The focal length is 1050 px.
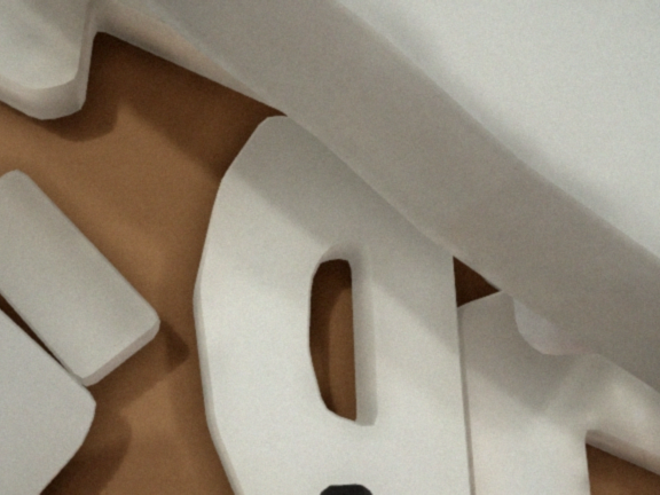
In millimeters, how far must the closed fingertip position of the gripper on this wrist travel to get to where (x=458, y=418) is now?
36

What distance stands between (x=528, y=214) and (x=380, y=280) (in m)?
0.058

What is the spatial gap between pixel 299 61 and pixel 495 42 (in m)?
0.019

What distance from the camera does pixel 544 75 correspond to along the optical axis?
8.1cm

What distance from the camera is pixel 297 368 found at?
0.454 feet

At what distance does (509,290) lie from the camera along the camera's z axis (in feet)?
0.340

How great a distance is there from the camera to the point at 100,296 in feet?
0.446

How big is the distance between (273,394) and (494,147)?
0.067m

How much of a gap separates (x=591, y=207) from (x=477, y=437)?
6.8cm

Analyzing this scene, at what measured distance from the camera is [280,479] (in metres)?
0.135

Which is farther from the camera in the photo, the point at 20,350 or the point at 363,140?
the point at 20,350

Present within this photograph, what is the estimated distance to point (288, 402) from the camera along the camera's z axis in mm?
137

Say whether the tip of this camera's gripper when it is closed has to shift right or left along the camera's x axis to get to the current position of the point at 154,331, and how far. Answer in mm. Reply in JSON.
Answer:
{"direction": "left", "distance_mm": 25}

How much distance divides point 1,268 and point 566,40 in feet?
0.270

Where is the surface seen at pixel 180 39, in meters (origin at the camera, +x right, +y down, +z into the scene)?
(-0.021, -0.029, 0.146)

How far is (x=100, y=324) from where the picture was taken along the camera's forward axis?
0.135 meters

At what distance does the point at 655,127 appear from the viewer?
82mm

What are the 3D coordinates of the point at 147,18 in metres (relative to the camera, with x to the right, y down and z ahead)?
(-0.025, -0.031, 0.144)

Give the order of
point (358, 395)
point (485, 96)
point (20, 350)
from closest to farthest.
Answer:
point (485, 96) → point (20, 350) → point (358, 395)

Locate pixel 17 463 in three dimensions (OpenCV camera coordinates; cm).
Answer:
(-3.8, 2.7, 12.9)

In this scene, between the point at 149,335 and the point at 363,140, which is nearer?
the point at 363,140

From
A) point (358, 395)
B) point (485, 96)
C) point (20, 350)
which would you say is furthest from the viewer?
point (358, 395)

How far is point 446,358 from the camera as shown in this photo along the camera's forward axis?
142 mm

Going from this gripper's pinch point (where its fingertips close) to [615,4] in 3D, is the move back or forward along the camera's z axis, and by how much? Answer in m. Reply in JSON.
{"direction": "back", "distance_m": 0.026}

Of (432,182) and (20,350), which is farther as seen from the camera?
(20,350)

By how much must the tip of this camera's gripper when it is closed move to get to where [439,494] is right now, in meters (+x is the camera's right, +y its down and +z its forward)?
(0.013, 0.003, 0.029)
